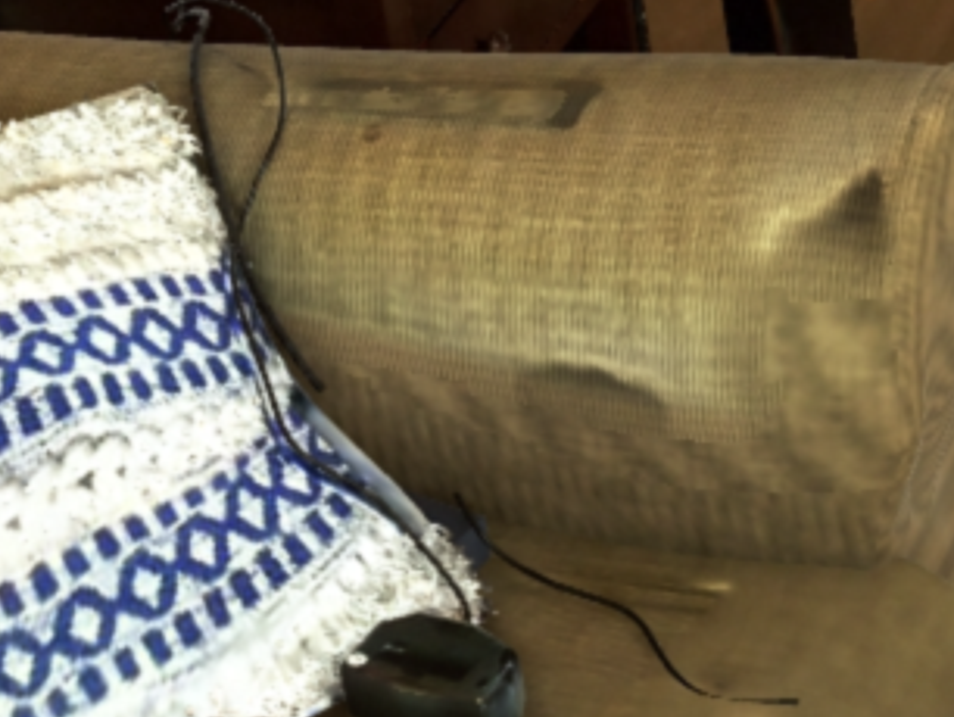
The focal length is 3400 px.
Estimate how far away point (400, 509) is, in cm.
186.2
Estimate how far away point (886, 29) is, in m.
3.478
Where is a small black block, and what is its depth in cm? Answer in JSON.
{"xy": [391, 671], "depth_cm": 176.0}
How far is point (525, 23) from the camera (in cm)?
260.9
